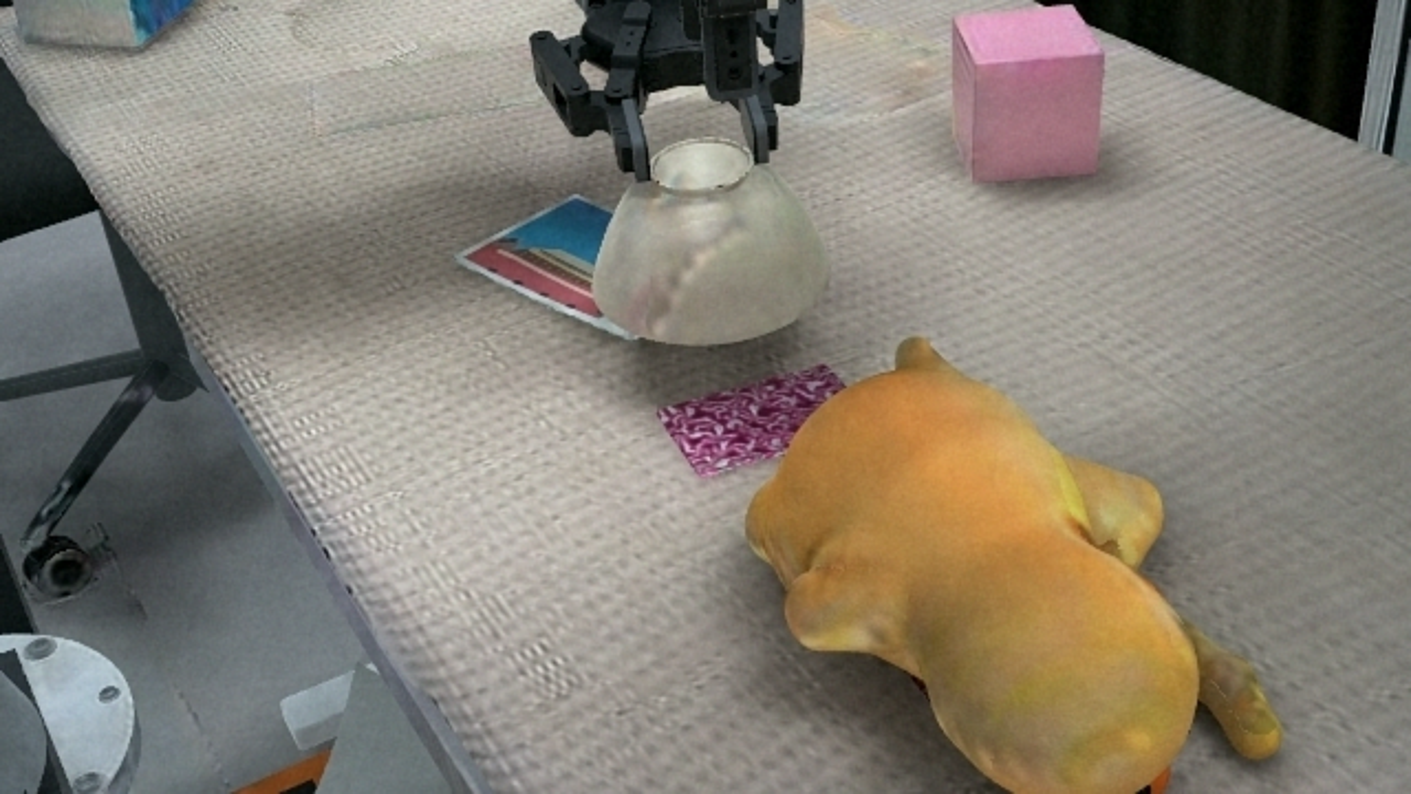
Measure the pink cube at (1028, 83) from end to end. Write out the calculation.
True size ≈ 9.8 cm
Edge pixels: (1028, 8), (1028, 178)
Size in the image = 178 − 8 = 170 px
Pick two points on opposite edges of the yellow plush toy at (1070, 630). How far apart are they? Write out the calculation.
True size ≈ 19.4 cm
Edge pixels: (795, 434), (1248, 758)
Size in the image = √((1248 − 795)² + (758 − 434)²) = 557 px
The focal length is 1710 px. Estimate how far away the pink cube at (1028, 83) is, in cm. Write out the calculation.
Distance from the camera = focal length × true size / size in the image = 1710 × 9.8 / 170 = 98.6 cm
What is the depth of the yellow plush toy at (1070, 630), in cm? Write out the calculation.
Distance from the camera = focal length × true size / size in the image = 1710 × 19.4 / 557 = 59.6 cm
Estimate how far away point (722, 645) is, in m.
0.664
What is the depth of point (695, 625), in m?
0.674
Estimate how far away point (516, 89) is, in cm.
111.8
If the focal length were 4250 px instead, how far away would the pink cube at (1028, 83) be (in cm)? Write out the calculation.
Distance from the camera = focal length × true size / size in the image = 4250 × 9.8 / 170 = 245.0 cm
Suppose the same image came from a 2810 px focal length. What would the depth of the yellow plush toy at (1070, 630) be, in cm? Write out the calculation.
Distance from the camera = focal length × true size / size in the image = 2810 × 19.4 / 557 = 97.9 cm
